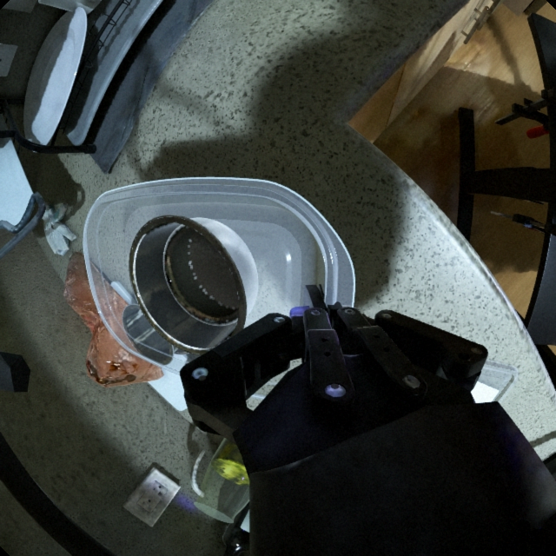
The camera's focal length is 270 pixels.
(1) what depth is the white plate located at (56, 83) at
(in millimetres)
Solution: 248
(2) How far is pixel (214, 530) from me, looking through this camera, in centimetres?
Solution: 35.9
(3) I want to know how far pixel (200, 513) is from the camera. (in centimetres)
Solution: 37.5
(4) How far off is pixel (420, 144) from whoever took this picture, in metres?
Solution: 0.897
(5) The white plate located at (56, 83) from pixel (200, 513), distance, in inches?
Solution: 33.2
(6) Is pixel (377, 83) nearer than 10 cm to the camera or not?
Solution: nope
